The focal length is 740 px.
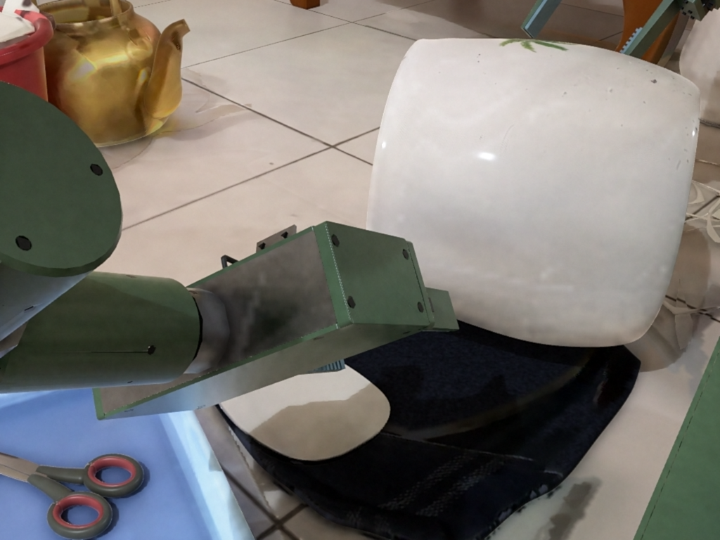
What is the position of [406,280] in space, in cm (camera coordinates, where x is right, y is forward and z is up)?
(2.0, 32.7, -0.5)

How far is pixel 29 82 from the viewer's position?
2.527 feet

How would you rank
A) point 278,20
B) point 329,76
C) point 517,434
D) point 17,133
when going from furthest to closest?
1. point 278,20
2. point 329,76
3. point 517,434
4. point 17,133

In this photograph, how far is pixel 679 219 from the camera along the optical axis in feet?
1.509

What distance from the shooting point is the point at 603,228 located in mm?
463

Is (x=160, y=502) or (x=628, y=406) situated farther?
(x=628, y=406)

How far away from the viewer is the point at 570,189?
0.464m

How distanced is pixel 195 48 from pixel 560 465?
103.9 centimetres

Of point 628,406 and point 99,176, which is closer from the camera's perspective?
point 99,176

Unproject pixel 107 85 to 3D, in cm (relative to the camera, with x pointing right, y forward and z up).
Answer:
(-30.8, 90.0, 22.6)

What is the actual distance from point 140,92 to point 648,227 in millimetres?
686

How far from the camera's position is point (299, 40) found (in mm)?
1323

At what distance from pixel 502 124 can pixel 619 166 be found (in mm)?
78

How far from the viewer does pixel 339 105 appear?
106.1 cm

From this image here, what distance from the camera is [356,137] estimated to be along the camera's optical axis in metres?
0.965

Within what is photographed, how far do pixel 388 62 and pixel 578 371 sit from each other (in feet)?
2.561

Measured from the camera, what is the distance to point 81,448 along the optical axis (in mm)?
502
